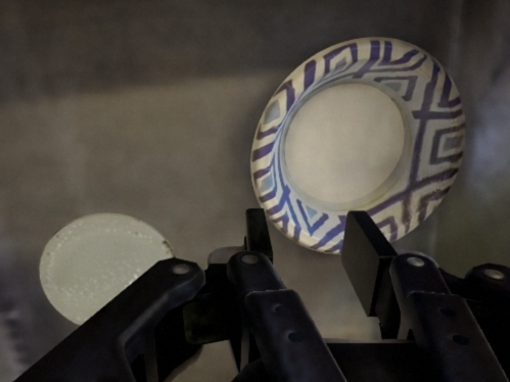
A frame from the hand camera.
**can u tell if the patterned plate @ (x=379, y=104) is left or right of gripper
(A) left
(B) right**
(B) right

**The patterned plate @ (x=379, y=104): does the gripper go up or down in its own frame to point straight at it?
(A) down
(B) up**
(B) up

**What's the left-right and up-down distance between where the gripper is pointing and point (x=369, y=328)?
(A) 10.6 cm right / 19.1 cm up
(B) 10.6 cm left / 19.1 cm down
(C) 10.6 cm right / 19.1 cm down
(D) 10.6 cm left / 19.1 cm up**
(C) 10.6 cm right / 19.1 cm down

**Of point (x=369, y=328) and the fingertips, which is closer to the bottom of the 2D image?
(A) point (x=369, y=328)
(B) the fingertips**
(A) point (x=369, y=328)

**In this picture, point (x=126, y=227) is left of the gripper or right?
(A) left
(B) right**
(A) left

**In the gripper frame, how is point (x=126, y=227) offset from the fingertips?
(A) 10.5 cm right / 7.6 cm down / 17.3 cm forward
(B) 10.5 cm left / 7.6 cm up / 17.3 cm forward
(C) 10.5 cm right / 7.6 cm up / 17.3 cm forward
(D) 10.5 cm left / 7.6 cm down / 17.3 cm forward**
(D) 10.5 cm left / 7.6 cm down / 17.3 cm forward

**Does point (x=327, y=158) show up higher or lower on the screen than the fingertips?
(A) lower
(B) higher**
(B) higher

